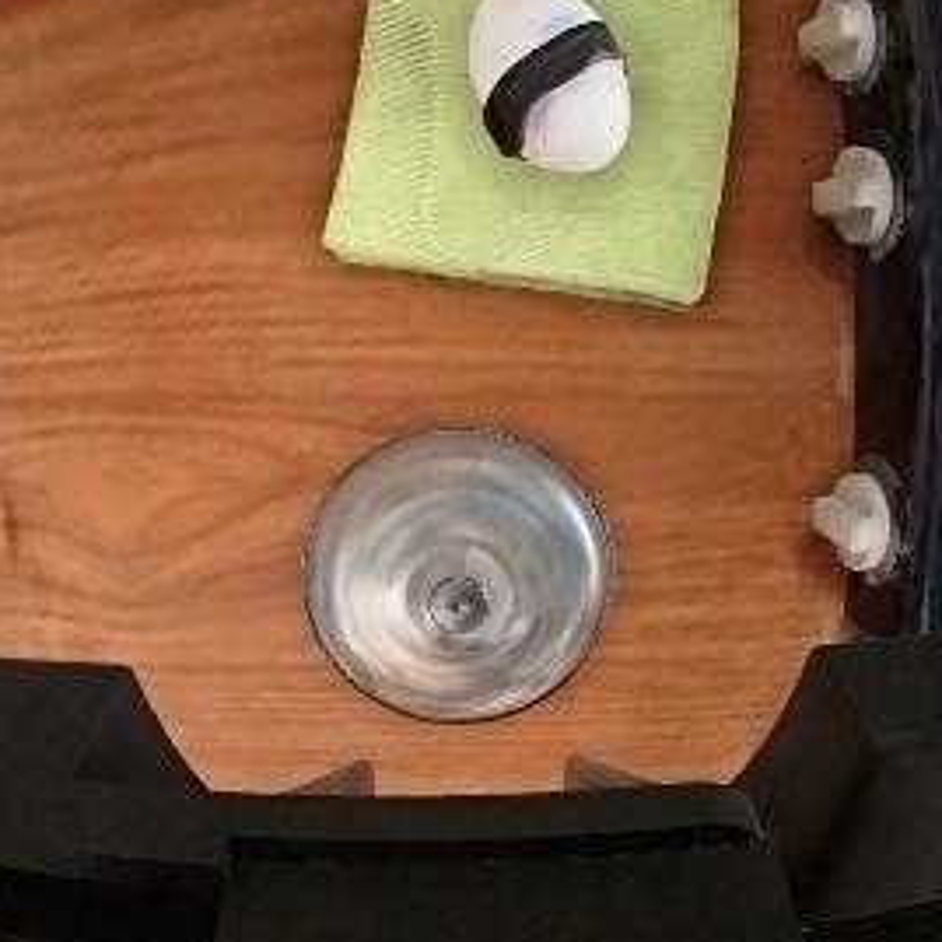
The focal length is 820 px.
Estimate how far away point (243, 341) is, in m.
0.228
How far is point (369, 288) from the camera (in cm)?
22.5
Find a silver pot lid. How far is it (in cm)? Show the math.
Position in the image: (481, 583)
Endpoints: (302, 574), (616, 574)
Size in the image = 616 - 302 = 314 px
True size ≈ 9.2 cm
Depth = focal length * true size / size in the image = 820 * 9.2 / 314 = 24.0 cm
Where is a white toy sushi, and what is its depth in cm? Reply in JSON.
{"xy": [544, 71], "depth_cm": 17.3}
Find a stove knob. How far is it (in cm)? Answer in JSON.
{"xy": [849, 36], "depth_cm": 18.2}
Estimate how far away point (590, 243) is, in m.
0.214
